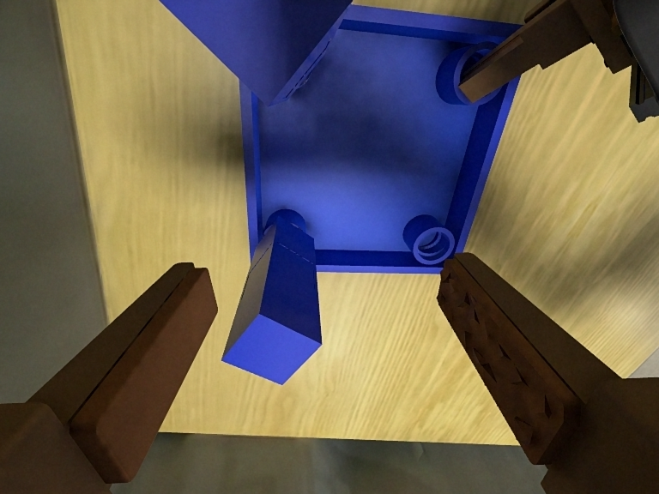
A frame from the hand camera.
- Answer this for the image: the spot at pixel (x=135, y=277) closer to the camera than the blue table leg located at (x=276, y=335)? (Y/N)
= N
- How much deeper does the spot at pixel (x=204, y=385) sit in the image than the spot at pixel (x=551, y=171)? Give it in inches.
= 3.2
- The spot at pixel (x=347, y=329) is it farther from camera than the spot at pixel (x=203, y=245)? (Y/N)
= Y
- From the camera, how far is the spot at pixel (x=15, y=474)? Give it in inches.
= 1.0
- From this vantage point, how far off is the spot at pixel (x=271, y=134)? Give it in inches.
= 7.6
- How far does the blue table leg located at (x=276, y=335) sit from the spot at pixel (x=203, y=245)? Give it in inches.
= 5.9
